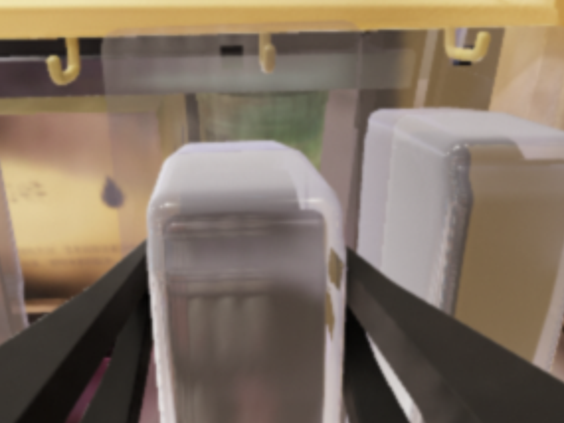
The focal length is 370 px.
depth to the spot at (123, 6):
5 inches.
foreground pick, the spot at (80, 113) vs the spot at (375, 414):
The spot at (375, 414).
camera range to the spot at (373, 398):
4 inches.
the spot at (507, 18) depth value:
6 inches.
the spot at (54, 244) camera distance:
13 inches.
depth of the spot at (6, 147):
11 inches.
the spot at (80, 113) / the spot at (123, 6) distance:
7 inches.
